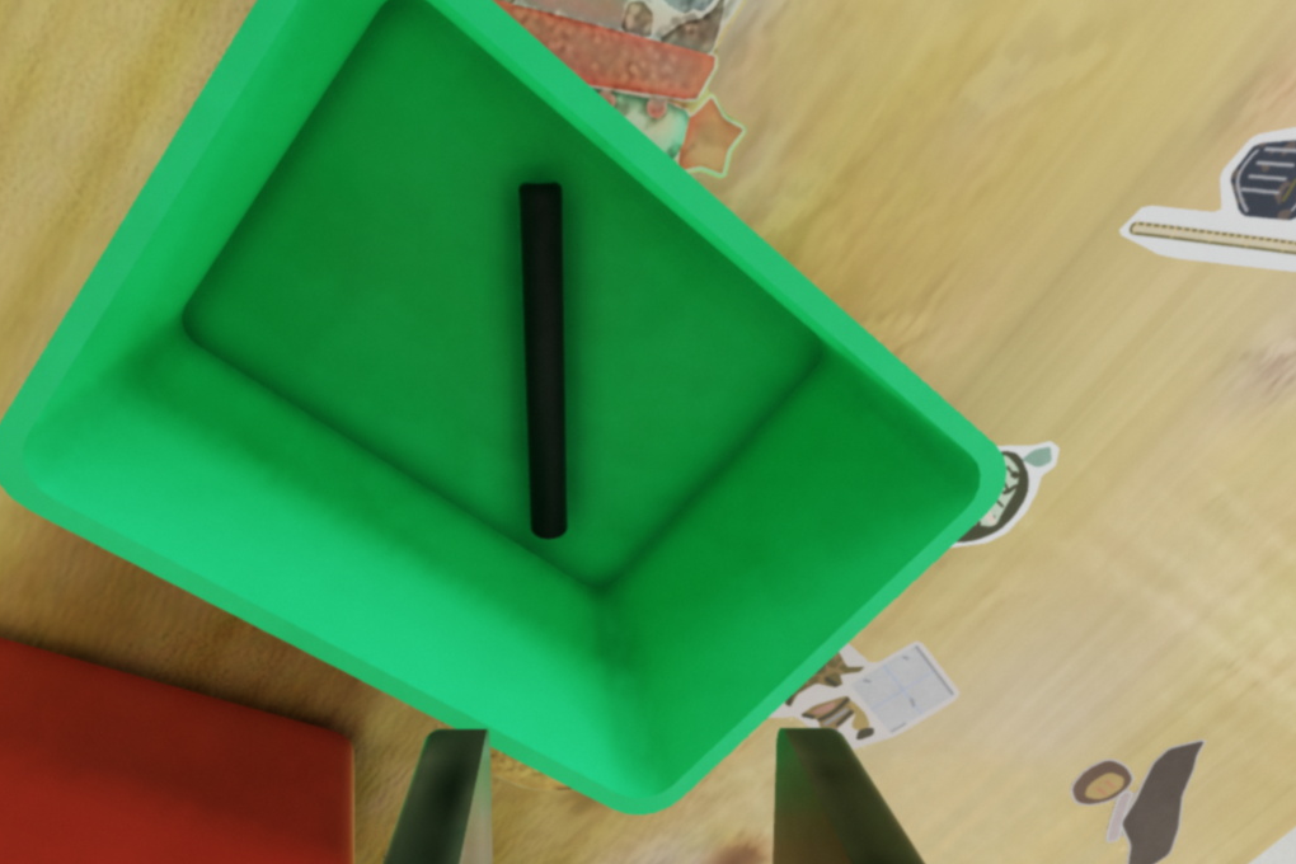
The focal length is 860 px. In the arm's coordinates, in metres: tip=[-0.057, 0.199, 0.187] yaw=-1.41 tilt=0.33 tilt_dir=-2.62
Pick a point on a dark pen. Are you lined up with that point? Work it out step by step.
Dark pen: pixel (539, 239)
Where the gripper would land: (547, 414)
Gap right in the picture ≈ -0.001 m
Gap up in the picture ≈ 0.042 m
Picture right, in the arm's axes = (cos(yaw), sin(yaw)) = (cos(-1.41), sin(-1.41)) = (0.160, -0.987)
Picture up, in the arm's axes = (-sin(yaw), cos(yaw)) = (0.987, 0.160)
Move = gap right * picture right + gap up * picture up = -0.001 * (0.160, -0.987) + 0.042 * (0.987, 0.160) = (0.041, 0.008) m
Goal = tip + move = (-0.057, 0.199) + (0.041, 0.008) = (-0.016, 0.207) m
Length of the move = sqrt(0.041^2 + 0.008^2) = 0.042 m
Lined up (within 0.02 m)? 0.042 >= 0.02, so no
